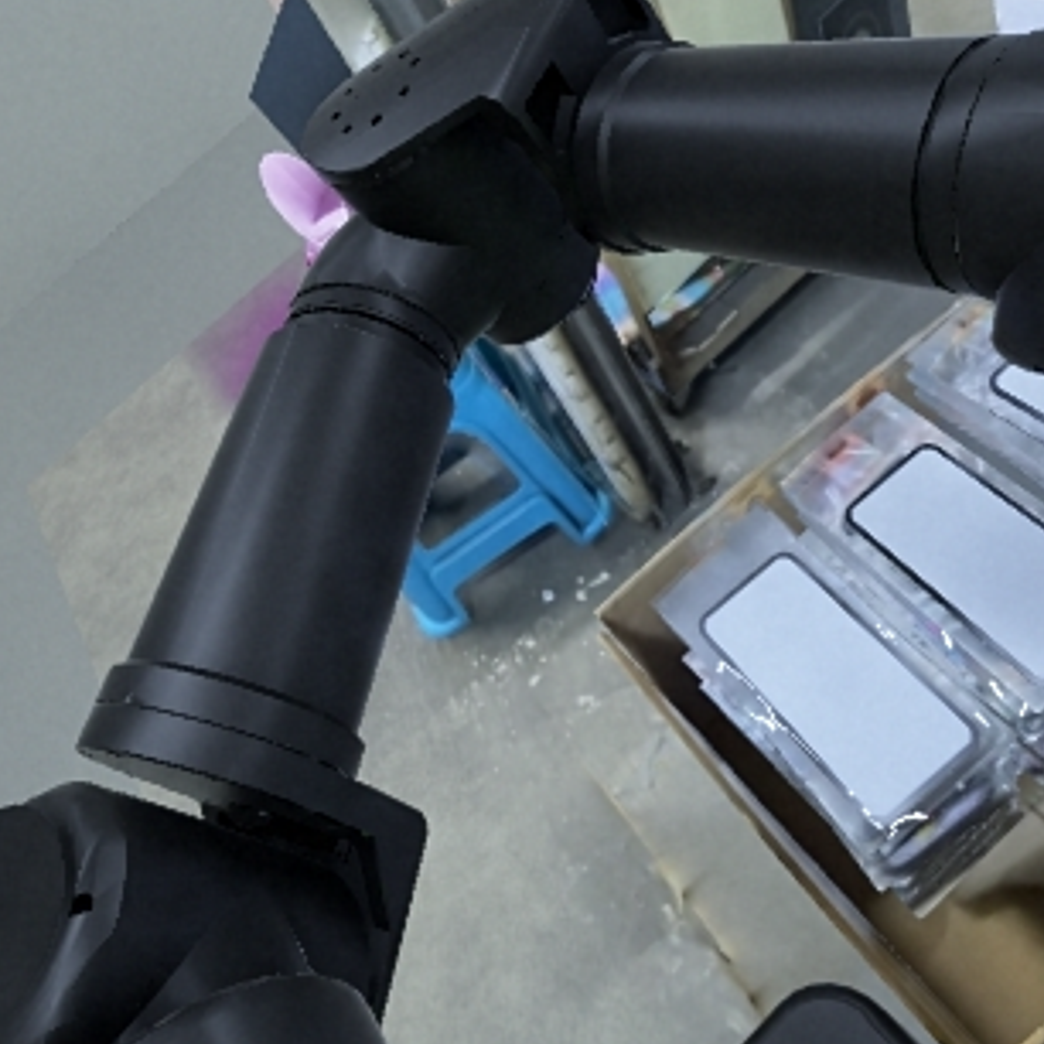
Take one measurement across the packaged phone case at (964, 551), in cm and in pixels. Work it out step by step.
True size ≈ 9.9 cm
Edge pixels: (916, 607), (1020, 488)
Size in pixels = √((1020 − 916)² + (607 − 488)²) = 158 px
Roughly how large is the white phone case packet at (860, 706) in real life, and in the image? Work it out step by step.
True size ≈ 19.9 cm
Edge pixels: (710, 546), (946, 798)
Size in pixels = √((946 − 710)² + (798 − 546)²) = 345 px
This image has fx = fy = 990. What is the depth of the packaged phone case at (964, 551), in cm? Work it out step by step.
Distance = focal length × true size / size in pixels = 990 × 9.9 / 158 = 62.0 cm
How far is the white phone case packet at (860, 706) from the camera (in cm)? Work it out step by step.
Distance = focal length × true size / size in pixels = 990 × 19.9 / 345 = 57.1 cm
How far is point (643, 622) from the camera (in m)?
0.668
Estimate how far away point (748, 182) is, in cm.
31.3
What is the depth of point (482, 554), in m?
1.674
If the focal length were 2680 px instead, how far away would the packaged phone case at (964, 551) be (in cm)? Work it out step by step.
Distance = focal length × true size / size in pixels = 2680 × 9.9 / 158 = 167.9 cm
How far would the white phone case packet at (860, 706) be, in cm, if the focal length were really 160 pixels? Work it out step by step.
Distance = focal length × true size / size in pixels = 160 × 19.9 / 345 = 9.2 cm
